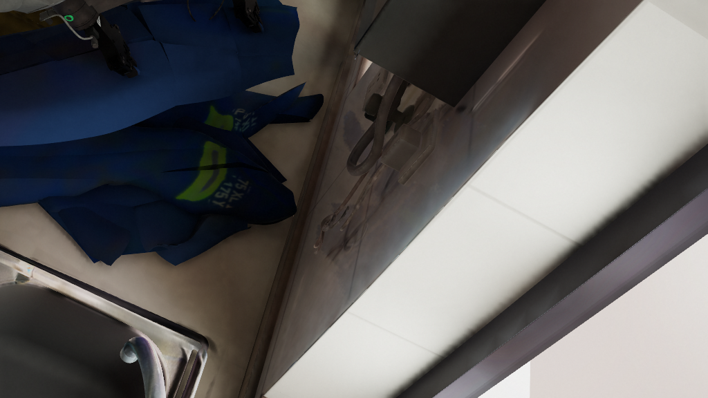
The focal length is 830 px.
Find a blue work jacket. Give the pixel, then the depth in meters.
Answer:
[175, 229], 1.547 meters

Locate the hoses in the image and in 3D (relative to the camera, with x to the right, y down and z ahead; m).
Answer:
(381, 112), at (0.039, -0.123, 1.184)

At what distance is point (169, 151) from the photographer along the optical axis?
156.2 cm

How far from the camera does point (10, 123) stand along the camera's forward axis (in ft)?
4.326

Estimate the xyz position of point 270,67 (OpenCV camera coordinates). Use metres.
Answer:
(-0.169, -0.267, 1.674)

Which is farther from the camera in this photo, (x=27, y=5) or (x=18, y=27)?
(x=18, y=27)

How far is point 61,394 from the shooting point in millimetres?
1479

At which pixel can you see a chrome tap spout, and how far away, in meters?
(151,381), 0.959 meters

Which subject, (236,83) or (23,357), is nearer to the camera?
(23,357)

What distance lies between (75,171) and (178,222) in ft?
0.686

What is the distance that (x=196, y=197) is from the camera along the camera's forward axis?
157.3 centimetres

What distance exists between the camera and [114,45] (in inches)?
52.79

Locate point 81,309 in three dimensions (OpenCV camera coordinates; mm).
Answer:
(-459, 187, 1393)

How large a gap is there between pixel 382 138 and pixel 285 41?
1.905 ft

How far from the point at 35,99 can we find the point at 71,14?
17.1cm

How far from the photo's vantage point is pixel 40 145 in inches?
57.35

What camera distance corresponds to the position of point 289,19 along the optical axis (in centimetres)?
169.6

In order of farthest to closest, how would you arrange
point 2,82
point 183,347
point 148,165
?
point 148,165 → point 183,347 → point 2,82

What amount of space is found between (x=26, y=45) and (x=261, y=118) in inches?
20.61

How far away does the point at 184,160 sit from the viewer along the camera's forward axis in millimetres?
1567
